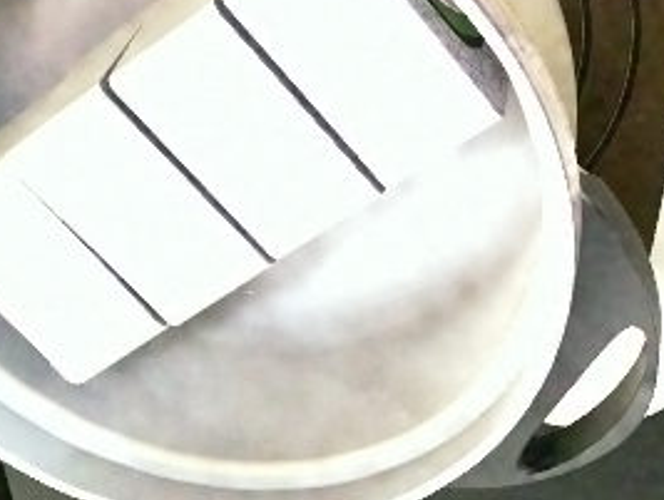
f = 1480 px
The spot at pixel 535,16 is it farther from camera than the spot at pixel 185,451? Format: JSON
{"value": false}
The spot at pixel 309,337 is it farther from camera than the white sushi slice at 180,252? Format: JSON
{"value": true}
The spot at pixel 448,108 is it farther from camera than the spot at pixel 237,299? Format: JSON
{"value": false}
